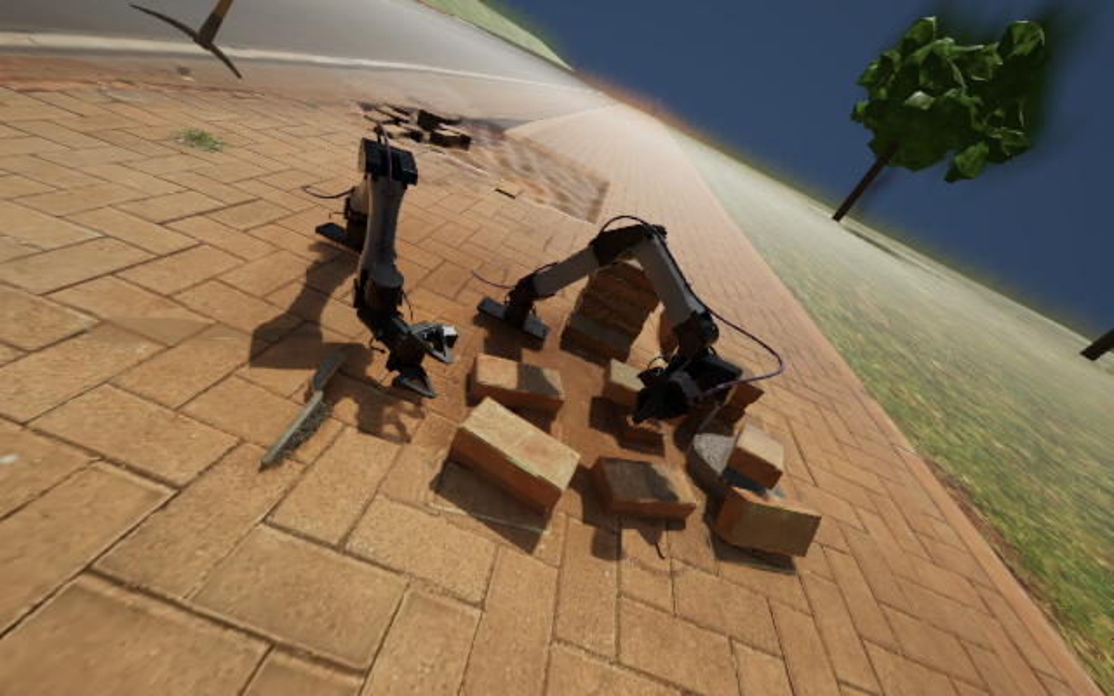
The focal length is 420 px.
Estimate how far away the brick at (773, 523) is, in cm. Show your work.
Physical span ~ 20.5 cm
Endpoints: (720, 512), (816, 533)
Span in the image = sqrt((816 - 720)**2 + (533 - 512)**2) = 98 px
Distance = focal length * physical span / span in the image = 420 * 20.5 / 98 = 87.9 cm
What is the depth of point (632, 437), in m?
0.972
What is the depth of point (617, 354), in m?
1.207
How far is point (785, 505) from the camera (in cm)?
85.1
